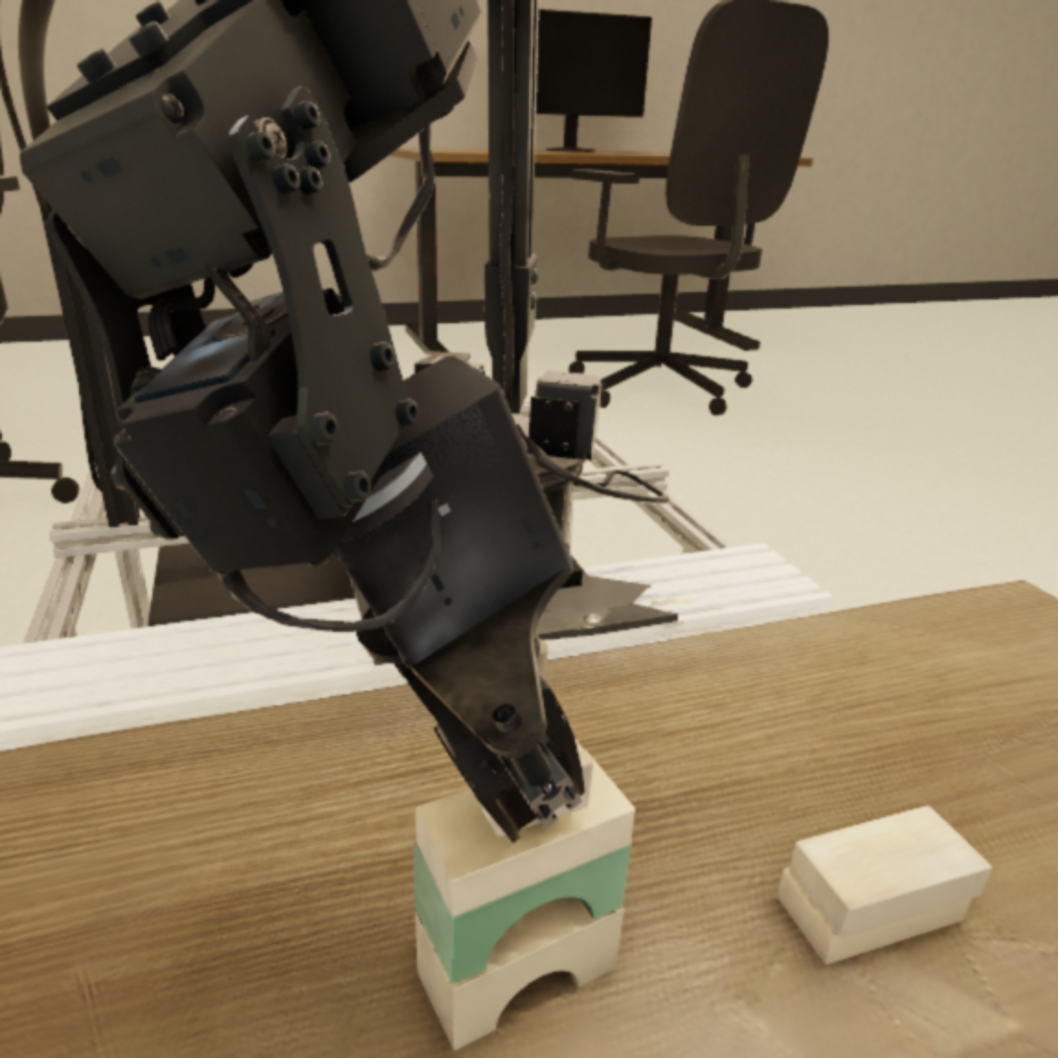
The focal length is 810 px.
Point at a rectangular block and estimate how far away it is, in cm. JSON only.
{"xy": [853, 882], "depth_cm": 27.4}
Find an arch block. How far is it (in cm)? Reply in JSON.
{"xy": [568, 921], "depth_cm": 25.8}
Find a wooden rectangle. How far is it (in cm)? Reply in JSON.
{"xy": [799, 908], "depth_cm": 29.0}
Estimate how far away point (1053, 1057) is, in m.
0.253
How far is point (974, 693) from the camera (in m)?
0.419
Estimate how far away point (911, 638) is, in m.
0.465
